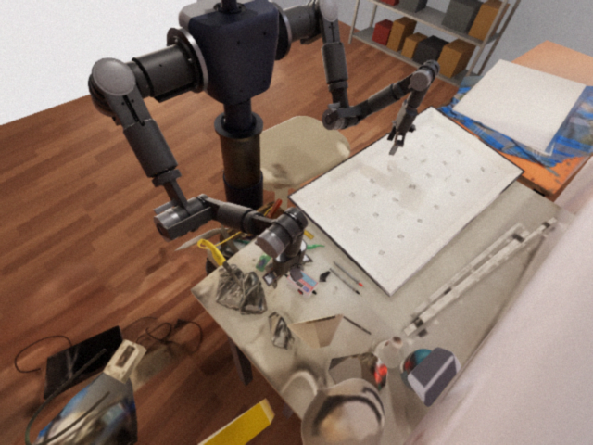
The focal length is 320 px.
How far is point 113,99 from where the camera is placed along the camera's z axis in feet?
2.523

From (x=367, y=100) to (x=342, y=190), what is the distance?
34.8cm

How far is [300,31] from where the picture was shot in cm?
111.8

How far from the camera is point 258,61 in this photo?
1.004 metres

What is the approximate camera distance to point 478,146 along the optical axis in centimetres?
149.8

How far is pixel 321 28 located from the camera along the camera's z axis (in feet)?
3.750

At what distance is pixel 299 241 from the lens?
73.4 cm

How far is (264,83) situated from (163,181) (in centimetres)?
51.0

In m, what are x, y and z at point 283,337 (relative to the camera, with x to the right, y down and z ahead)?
(-0.039, 0.331, 0.931)

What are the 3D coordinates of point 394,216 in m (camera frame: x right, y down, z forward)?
(0.378, -0.023, 1.256)

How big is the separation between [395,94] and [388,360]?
83.5 cm

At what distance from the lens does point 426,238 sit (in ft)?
3.967

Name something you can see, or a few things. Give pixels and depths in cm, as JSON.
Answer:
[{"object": "white led backlight panel", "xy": [406, 187], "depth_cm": 134.3}, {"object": "loose white led strip", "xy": [442, 303], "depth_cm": 105.4}]

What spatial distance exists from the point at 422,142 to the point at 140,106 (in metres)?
1.198

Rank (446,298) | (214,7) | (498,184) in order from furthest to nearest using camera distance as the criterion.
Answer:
(498,184) → (446,298) → (214,7)

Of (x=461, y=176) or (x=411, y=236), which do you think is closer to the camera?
(x=411, y=236)

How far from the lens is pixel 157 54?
854 millimetres

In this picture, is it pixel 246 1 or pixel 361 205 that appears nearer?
pixel 246 1
